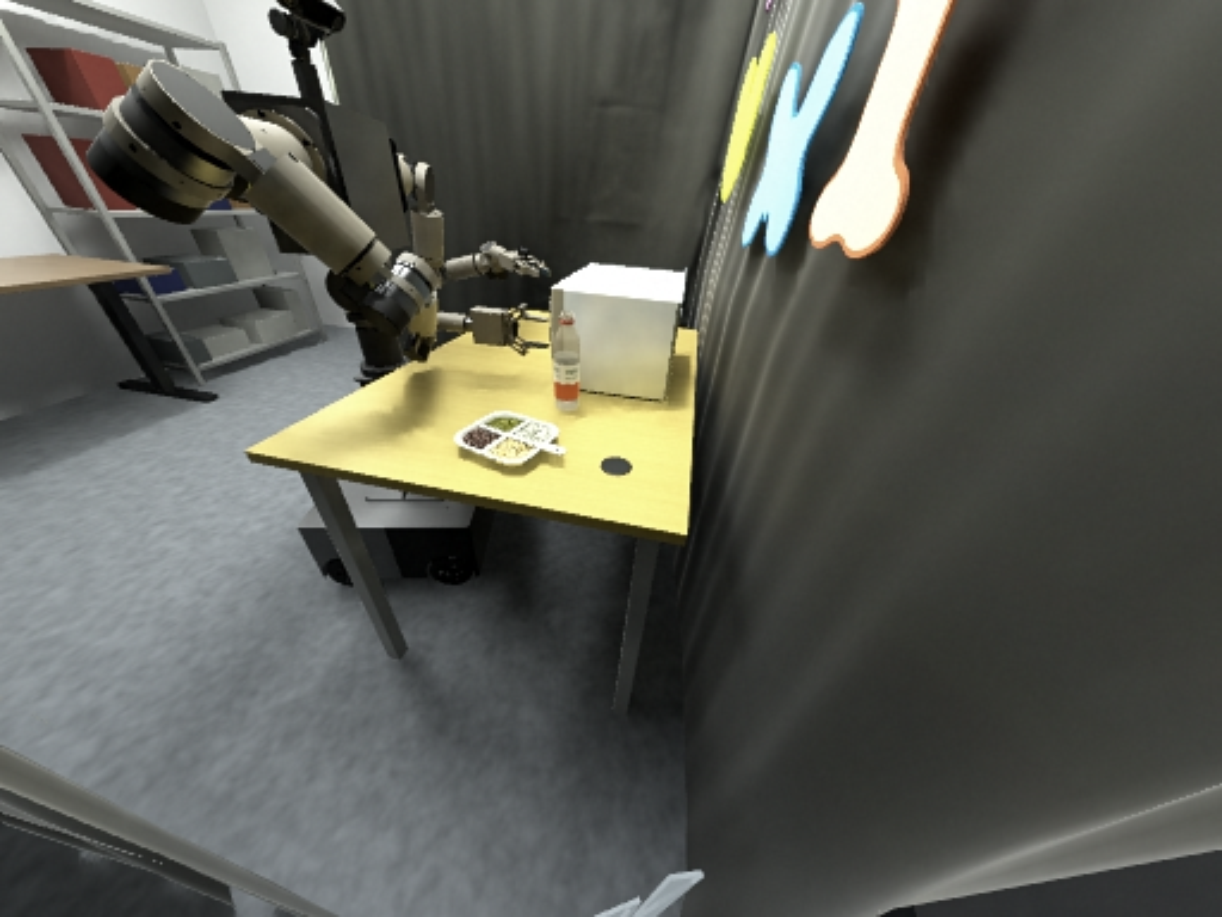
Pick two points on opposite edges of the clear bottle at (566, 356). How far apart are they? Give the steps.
Physical size ≈ 21.0 cm
Edge pixels: (566, 313), (566, 410)
Apparent size = 410 - 313 = 97 px
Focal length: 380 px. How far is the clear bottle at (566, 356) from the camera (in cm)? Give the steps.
Depth = focal length × physical size / apparent size = 380 × 21.0 / 97 = 82.3 cm
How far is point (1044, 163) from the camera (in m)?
0.24
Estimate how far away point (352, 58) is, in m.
1.60
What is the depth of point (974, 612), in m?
0.22
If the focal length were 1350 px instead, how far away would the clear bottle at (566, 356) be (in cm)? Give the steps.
Depth = focal length × physical size / apparent size = 1350 × 21.0 / 97 = 292.3 cm
